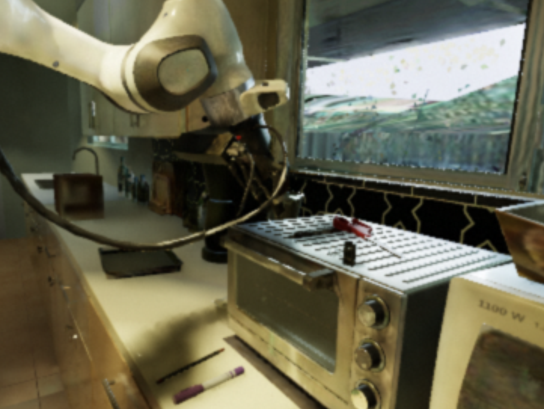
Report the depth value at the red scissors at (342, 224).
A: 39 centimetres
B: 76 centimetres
B
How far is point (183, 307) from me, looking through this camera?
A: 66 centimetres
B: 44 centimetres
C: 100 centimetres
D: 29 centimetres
C
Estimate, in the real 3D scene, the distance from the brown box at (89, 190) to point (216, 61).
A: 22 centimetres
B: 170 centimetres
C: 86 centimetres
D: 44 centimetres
B
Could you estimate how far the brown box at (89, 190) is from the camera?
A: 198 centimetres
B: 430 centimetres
A
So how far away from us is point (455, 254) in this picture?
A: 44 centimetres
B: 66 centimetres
B
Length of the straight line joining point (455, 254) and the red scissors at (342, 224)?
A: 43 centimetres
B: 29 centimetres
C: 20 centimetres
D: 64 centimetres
C
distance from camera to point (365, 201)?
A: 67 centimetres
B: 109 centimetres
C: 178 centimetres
B
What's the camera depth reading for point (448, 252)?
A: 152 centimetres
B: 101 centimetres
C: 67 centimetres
C
